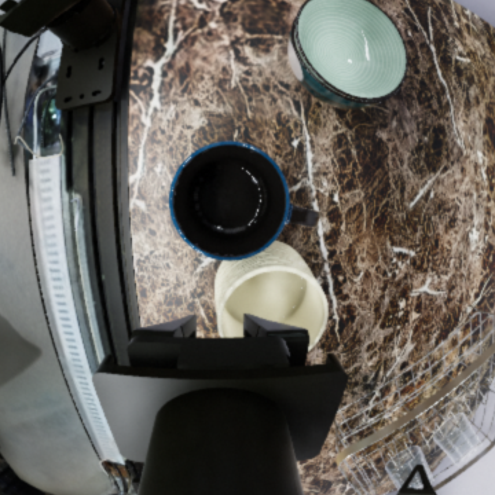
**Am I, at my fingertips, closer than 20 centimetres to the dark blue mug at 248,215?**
Yep

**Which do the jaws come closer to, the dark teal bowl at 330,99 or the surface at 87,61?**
The dark teal bowl at 330,99 is nearer.

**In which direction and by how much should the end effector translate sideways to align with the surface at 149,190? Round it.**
From here, 7 centimetres to the left.

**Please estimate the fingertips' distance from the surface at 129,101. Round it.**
Around 24 centimetres, I'd say.

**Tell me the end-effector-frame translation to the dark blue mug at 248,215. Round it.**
Move 3 centimetres to the right, 7 centimetres up and 9 centimetres forward.

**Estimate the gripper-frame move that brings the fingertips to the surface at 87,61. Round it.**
Measured from the fingertips in the tool frame, the surface at 87,61 lies 14 centimetres to the left, 24 centimetres up and 8 centimetres forward.

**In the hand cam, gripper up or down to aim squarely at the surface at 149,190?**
Should be up.

